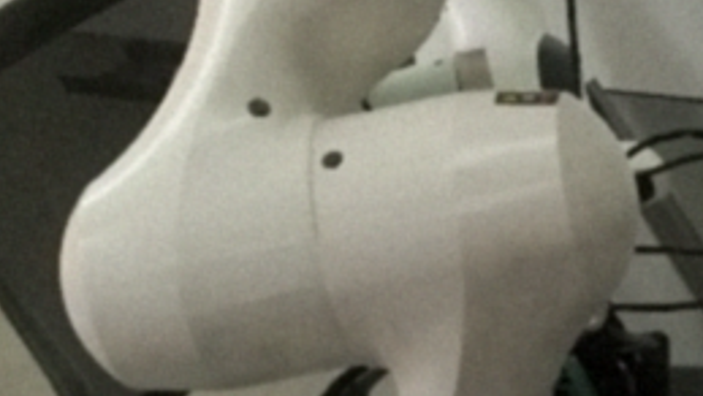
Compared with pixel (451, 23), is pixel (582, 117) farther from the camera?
nope
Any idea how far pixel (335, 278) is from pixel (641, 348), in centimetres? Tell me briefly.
From pixel (335, 278) to pixel (641, 348) it is 72 cm.
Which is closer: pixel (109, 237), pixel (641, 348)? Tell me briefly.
Between pixel (641, 348) and pixel (109, 237), the nearer to the camera turns out to be pixel (109, 237).
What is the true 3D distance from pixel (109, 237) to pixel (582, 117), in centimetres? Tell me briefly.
The distance separating pixel (109, 237) and pixel (582, 117) is roughly 21 cm.
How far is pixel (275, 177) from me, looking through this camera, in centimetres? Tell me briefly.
Pixel (275, 177) is at a depth of 145 cm.
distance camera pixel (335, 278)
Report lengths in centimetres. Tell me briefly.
The z-distance from the camera to pixel (335, 278) is 144 cm.
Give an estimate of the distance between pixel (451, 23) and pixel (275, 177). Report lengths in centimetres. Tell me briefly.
Pixel (451, 23) and pixel (275, 177) are 62 cm apart.
